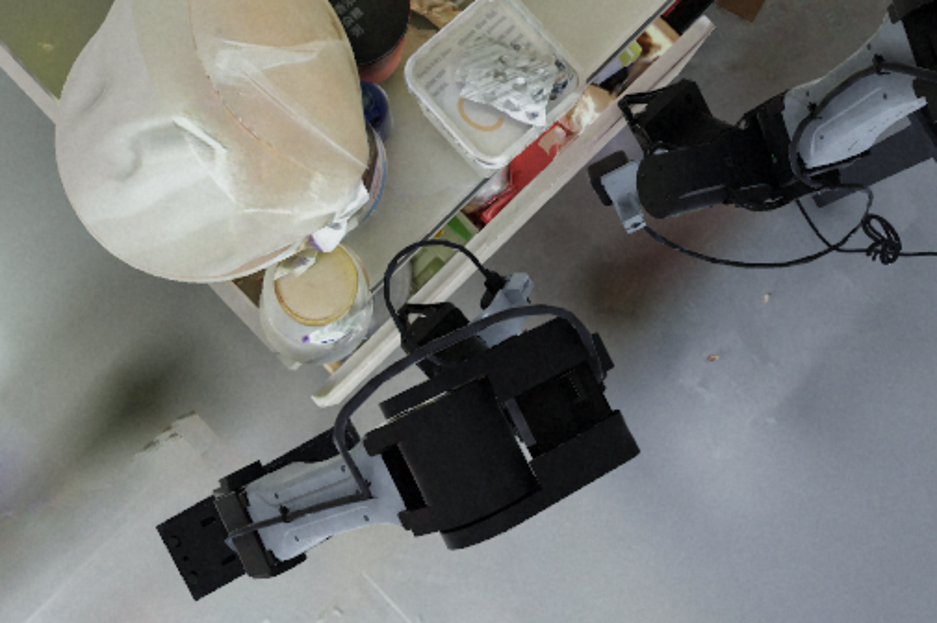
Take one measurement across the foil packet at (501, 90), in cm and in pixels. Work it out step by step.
Actual size ≈ 6.7 cm
Edges: (466, 80), (545, 103)
Size in the image = √((545 - 466)² + (103 - 80)²) = 82 px
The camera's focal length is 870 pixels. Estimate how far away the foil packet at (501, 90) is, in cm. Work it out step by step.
Distance from the camera = focal length · actual size / size in the image = 870 · 6.7 / 82 = 71.1 cm
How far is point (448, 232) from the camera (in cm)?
100.6
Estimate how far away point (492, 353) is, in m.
0.475
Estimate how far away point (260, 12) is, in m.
0.622
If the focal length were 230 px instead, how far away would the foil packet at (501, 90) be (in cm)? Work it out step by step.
Distance from the camera = focal length · actual size / size in the image = 230 · 6.7 / 82 = 18.8 cm
